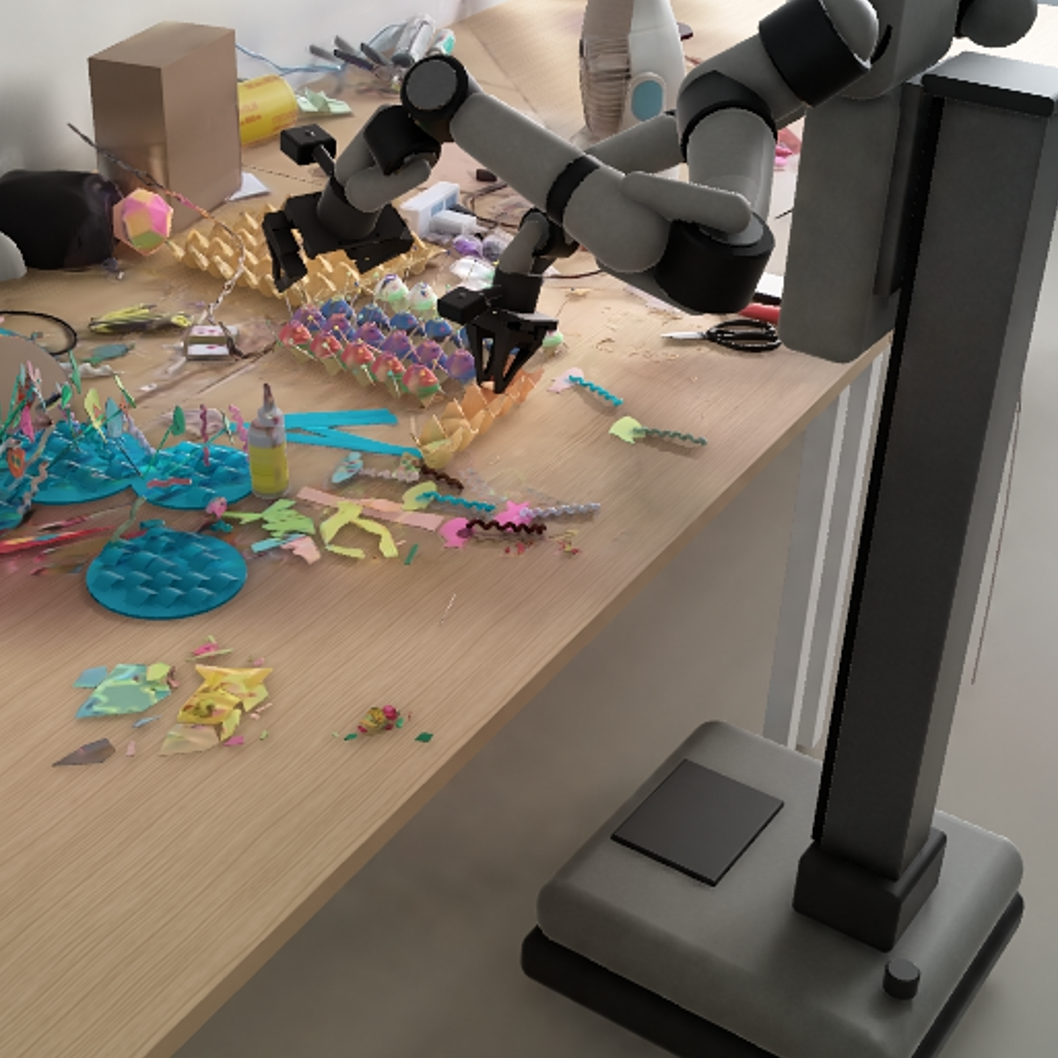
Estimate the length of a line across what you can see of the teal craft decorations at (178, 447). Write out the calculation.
Real size ≈ 11.2 cm
Edges: (174, 509), (181, 410)
Apparent size = sqrt((181 - 174)^2 + (509 - 410)^2) = 99 px
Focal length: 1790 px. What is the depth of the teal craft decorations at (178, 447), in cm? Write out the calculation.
Distance from the camera = focal length * real size / apparent size = 1790 * 11.2 / 99 = 202.5 cm
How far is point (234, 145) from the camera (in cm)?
273.7
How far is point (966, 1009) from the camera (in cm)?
220.8
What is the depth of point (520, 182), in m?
1.526
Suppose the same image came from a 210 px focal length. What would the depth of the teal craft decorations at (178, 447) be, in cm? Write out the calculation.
Distance from the camera = focal length * real size / apparent size = 210 * 11.2 / 99 = 23.8 cm
